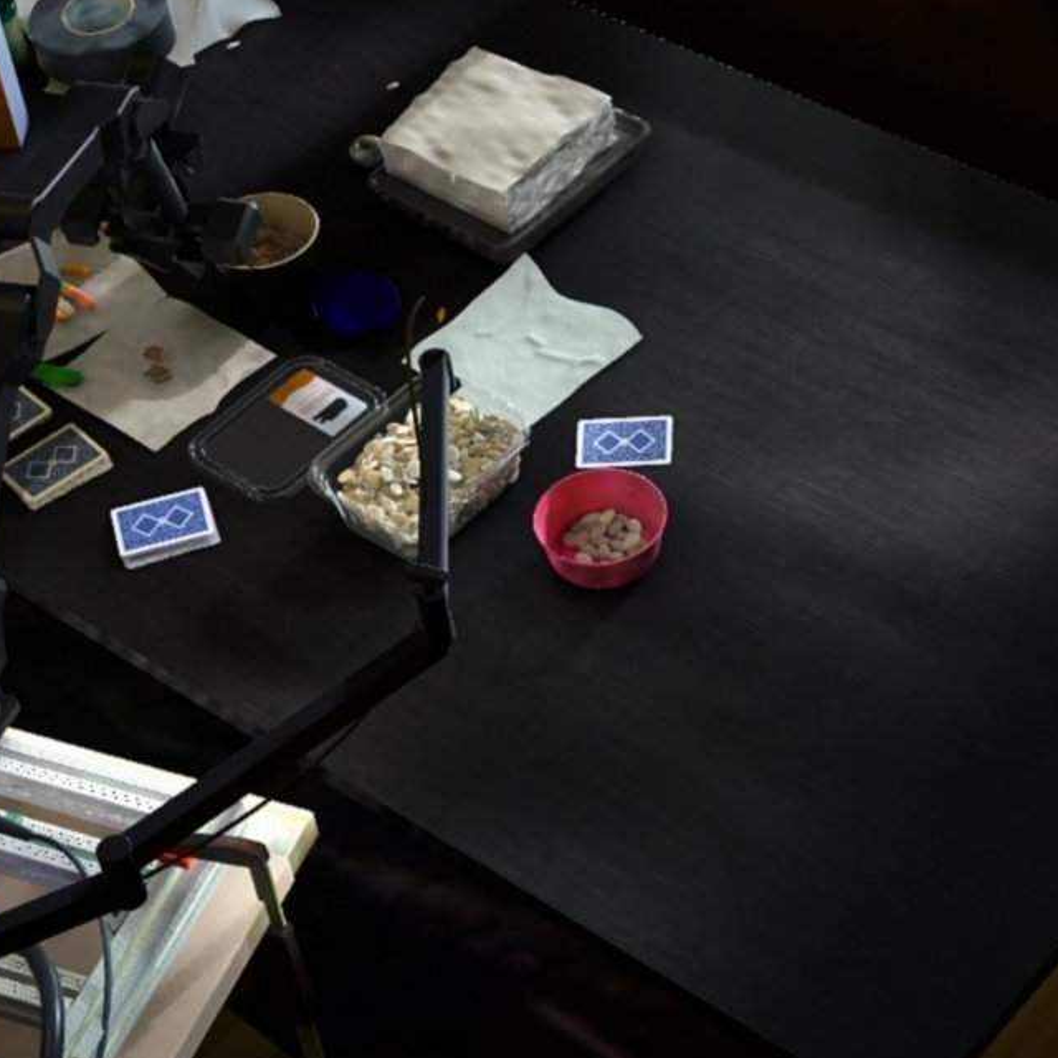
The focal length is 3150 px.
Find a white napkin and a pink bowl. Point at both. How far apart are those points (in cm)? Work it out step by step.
White napkin: at (190, 346), depth: about 307.4 cm
Pink bowl: at (582, 485), depth: about 284.3 cm
Difference across the image: about 41.0 cm
Depth difference = 307.4 - 284.3 = 23.1 cm
Distance = sqrt(difference across the image^2 + depth difference^2) = sqrt(41.0^2 + 23.1^2) = 47.1 cm
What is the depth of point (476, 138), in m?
3.126
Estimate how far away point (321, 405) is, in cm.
299.6
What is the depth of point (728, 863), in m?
2.571
